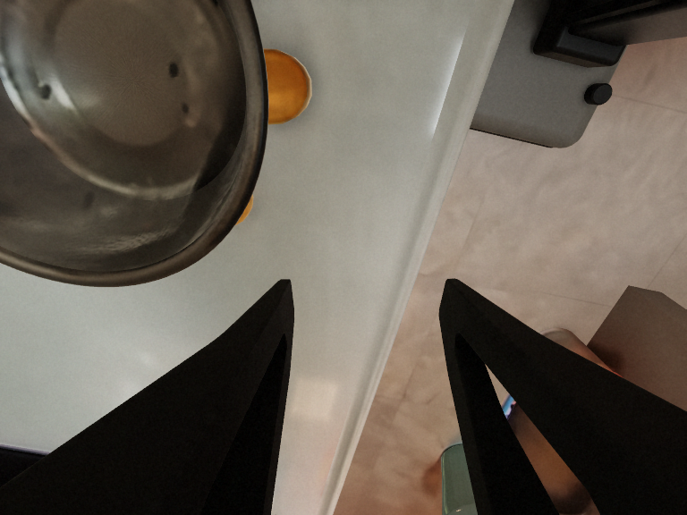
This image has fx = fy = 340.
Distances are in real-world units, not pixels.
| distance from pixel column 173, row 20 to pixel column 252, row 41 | 9 cm |
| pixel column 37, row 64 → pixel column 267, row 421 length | 22 cm |
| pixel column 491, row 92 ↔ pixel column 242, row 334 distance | 82 cm |
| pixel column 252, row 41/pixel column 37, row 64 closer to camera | Pixel column 252, row 41 |
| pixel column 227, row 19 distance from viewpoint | 16 cm |
